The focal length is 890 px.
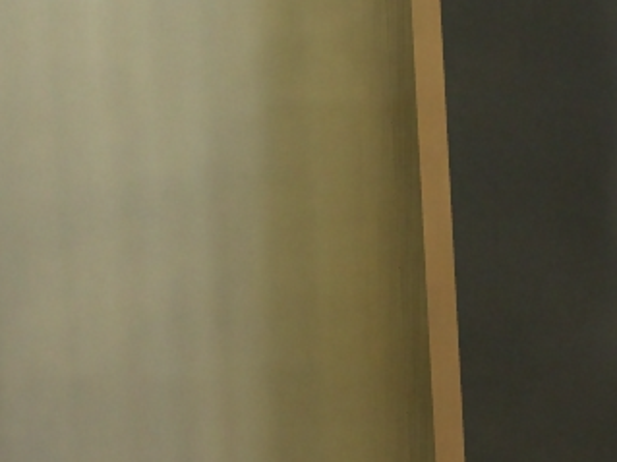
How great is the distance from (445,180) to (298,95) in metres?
0.010

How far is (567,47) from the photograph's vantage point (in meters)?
0.397

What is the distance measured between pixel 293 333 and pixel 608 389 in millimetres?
397

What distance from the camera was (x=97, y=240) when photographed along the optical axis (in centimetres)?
5.4

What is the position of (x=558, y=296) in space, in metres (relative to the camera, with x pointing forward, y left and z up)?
(0.428, -0.115, -0.030)

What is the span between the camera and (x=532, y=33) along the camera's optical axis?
0.401m

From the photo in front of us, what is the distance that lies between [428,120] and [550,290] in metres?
0.397

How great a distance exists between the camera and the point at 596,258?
423 mm

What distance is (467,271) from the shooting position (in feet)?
1.436

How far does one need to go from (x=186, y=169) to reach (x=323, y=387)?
0.015m

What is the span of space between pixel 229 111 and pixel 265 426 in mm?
19

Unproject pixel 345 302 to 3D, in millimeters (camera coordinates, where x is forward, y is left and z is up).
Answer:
(53, -2, -4)

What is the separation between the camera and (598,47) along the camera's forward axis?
39.5 centimetres

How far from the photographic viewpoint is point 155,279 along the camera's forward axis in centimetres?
5.4

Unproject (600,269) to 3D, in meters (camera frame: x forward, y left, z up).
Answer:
(0.422, -0.133, -0.017)

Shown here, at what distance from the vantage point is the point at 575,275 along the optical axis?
1.396 ft

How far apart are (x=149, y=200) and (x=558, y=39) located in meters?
0.375

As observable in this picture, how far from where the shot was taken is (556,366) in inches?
16.86
